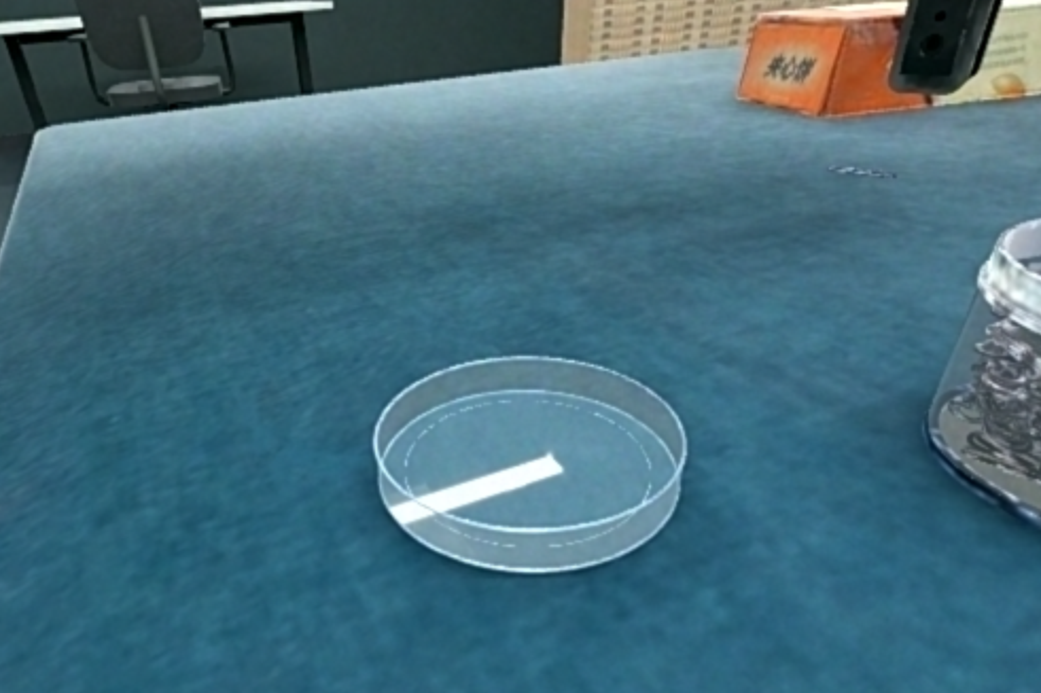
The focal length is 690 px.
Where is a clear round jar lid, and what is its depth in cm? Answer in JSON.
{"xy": [478, 448], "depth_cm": 14.7}
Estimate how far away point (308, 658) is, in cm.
10.5
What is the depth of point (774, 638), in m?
0.10
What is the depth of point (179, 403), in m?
0.17
